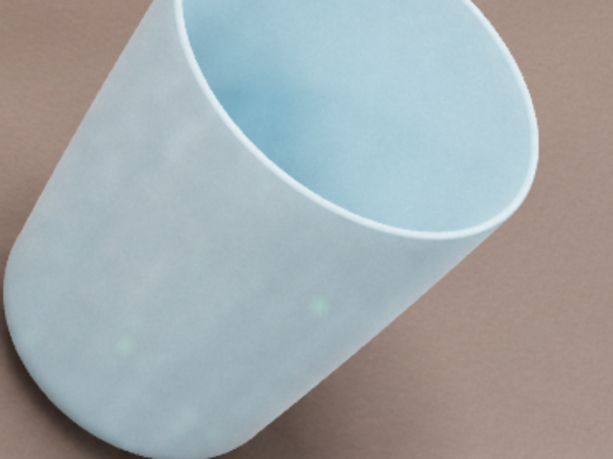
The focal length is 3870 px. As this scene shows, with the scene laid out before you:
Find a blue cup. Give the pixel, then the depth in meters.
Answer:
[238,197], 0.628 meters

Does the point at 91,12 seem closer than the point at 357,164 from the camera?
No

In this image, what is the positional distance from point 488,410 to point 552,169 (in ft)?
0.243

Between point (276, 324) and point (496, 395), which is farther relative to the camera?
point (496, 395)

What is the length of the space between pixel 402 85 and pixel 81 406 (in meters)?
0.081

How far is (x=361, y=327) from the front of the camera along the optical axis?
65.4cm

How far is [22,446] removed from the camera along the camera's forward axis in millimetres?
676

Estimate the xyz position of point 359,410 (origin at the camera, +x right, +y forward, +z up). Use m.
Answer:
(0.010, 0.725, -0.034)

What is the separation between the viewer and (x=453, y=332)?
75.2cm

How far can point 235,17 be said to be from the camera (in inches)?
26.84

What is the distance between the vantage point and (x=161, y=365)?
66.0cm

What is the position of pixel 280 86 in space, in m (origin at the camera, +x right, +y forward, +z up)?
(-0.005, 0.695, 0.026)

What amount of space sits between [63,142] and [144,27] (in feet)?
0.281

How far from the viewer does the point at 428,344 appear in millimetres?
746

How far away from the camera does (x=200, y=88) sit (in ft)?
2.049

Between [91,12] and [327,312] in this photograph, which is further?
[91,12]

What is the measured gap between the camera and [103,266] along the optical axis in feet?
2.148

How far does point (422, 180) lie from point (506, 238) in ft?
0.313
